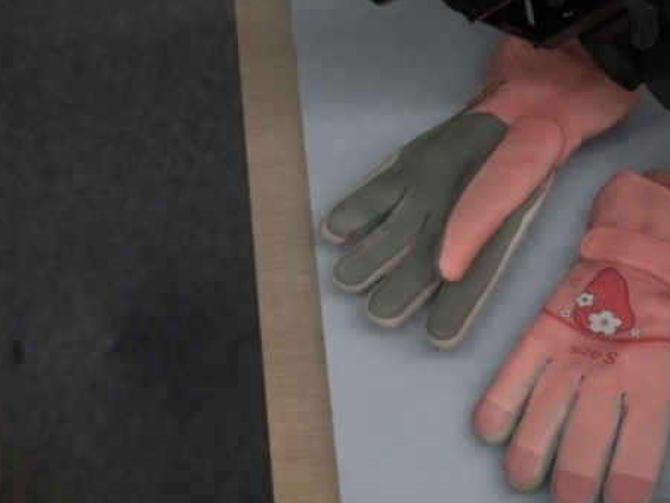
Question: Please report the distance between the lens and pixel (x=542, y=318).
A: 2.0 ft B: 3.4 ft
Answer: B

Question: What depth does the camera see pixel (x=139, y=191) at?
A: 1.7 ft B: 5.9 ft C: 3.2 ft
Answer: B

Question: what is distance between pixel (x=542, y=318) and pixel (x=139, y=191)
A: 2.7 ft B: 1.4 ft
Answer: A

